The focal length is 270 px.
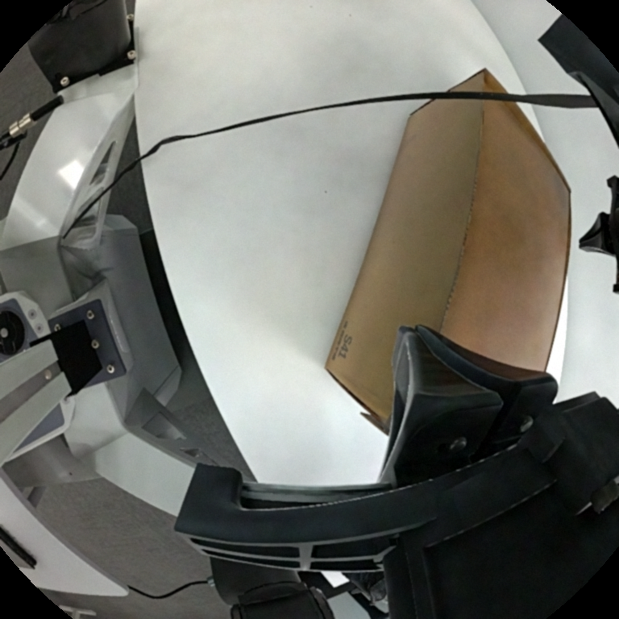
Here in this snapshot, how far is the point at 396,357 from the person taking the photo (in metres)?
0.116

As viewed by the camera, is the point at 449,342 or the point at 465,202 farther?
the point at 465,202

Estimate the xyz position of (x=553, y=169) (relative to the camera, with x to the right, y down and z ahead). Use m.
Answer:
(0.286, -0.164, 0.190)

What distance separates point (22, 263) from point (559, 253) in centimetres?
62.8

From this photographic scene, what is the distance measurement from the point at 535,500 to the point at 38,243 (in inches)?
16.63

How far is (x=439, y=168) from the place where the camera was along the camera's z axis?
0.178 m

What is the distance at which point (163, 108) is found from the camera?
174mm

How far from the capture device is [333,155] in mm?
233

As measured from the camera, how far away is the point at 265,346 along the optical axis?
0.239 m

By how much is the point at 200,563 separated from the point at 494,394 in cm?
202.1

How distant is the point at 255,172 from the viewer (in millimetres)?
213

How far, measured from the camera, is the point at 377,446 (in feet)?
0.994

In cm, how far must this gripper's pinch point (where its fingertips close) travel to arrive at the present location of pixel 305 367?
14.8

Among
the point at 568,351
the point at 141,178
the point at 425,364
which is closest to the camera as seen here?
the point at 425,364

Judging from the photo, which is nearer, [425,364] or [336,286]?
[425,364]

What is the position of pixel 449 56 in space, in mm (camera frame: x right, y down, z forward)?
(238, -431, 264)

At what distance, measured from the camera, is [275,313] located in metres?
0.238

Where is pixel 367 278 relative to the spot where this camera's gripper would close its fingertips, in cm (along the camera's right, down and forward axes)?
(0.5, -4.3, 11.5)

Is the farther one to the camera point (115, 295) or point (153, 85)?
point (115, 295)

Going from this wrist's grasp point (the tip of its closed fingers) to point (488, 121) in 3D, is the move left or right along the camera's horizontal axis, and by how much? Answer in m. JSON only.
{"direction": "right", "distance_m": 0.104}

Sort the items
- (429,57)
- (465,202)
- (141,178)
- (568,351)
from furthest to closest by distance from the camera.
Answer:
(141,178) → (568,351) → (429,57) → (465,202)

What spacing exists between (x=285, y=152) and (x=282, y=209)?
57mm

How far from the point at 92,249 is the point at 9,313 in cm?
20.0

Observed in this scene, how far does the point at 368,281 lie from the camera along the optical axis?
234 millimetres

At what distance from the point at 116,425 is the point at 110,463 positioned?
6.1 cm

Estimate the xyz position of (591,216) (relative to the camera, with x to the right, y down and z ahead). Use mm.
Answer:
(655, -216, 344)

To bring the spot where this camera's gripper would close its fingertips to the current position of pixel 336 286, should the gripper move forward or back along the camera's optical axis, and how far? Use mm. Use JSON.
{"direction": "forward", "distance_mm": 131}
